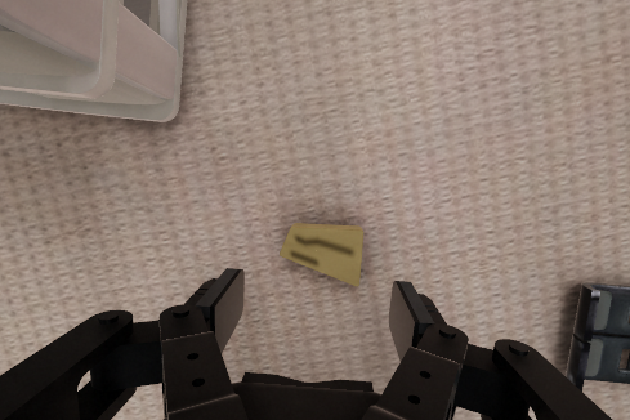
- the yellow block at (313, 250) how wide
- 28 mm
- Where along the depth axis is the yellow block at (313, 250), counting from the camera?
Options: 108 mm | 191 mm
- 191 mm
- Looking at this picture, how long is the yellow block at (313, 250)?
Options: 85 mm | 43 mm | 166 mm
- 43 mm
